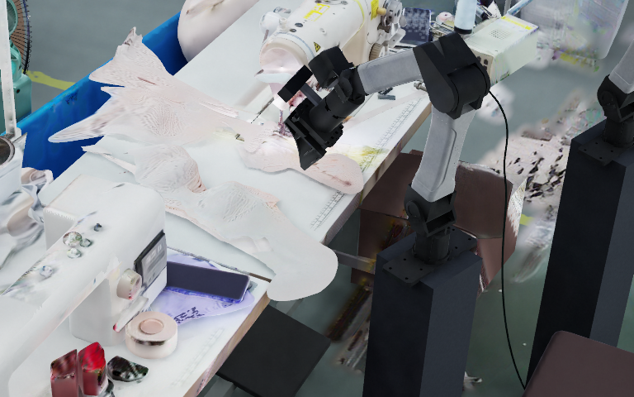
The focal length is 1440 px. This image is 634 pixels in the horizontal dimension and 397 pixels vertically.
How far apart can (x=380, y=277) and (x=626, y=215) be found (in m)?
0.673

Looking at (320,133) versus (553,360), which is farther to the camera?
(553,360)

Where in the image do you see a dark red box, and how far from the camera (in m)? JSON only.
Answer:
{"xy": [63, 375], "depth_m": 2.268}

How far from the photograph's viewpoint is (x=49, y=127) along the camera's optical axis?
3064 mm

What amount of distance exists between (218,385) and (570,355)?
865mm

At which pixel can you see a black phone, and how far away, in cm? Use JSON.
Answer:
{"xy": [232, 282], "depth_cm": 256.4}

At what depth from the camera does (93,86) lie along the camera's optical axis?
3.177 meters

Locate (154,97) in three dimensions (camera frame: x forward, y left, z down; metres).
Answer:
(3.002, 0.338, -0.211)

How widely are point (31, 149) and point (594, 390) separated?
126.1cm

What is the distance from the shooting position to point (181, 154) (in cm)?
280.8

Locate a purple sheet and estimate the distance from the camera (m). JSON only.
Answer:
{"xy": [201, 306], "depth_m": 2.510}

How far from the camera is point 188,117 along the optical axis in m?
2.999

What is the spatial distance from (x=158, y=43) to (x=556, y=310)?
3.639 feet

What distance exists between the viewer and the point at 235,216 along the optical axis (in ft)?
8.796

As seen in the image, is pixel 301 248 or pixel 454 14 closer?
pixel 301 248

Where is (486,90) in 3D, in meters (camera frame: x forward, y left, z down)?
(2.463, -0.290, -0.184)

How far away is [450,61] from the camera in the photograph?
2.483 m

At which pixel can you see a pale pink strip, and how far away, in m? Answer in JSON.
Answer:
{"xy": [351, 124], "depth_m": 3.027}

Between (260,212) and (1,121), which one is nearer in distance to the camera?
(260,212)

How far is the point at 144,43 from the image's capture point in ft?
10.908

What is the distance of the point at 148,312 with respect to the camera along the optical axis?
2450 mm
